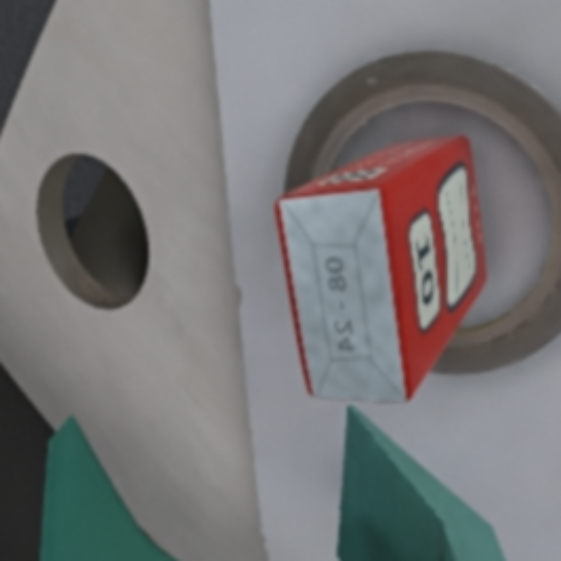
**Question:** Of point (177, 358) and point (372, 305), is the latter farther from the camera?
**Answer:** no

**Question:** Range to point (551, 143)? I need it in millimeters. Leave out the unit.
**Answer:** 169

**Question:** Please determine whether point (131, 559) is closer to the camera than point (511, 370).
**Answer:** yes

**Question:** Depth of point (532, 351) from the viewer? I need it in millimeters. Leave out the unit.
**Answer:** 192

**Question:** distance from point (131, 559) to point (532, 351)? I need it in millimeters. Leave out the unit.
**Answer:** 155

**Question:** camera to point (47, 206) distance pls
I need it in millimeters. Leave out the unit.
**Answer:** 316

**Question:** how far is it point (372, 305) to point (551, 143)
I need it in millimeters. Leave out the unit.
**Answer:** 82

